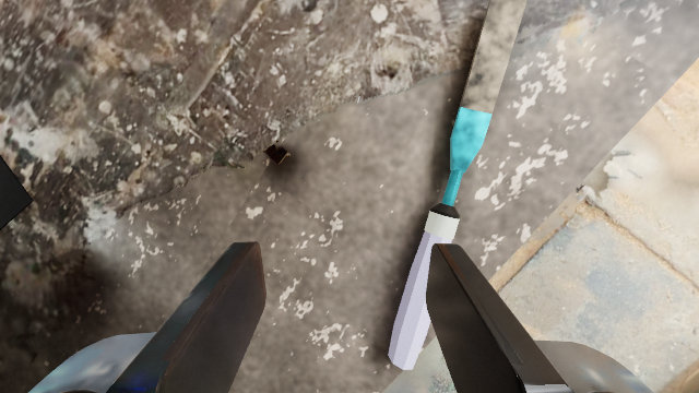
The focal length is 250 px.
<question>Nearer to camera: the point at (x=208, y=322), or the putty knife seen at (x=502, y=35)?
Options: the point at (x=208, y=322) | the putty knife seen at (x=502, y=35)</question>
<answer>the point at (x=208, y=322)</answer>
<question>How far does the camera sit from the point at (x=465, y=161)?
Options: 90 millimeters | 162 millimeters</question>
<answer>162 millimeters</answer>
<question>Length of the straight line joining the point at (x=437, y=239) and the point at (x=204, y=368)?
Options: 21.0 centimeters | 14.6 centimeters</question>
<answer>14.6 centimeters</answer>
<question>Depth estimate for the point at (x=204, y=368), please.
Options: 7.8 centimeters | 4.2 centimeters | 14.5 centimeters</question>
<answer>4.2 centimeters</answer>
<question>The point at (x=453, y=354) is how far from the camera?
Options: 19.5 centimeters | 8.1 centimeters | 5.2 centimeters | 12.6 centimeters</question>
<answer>5.2 centimeters</answer>
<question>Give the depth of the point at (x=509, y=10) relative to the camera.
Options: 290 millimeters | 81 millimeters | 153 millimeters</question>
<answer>153 millimeters</answer>
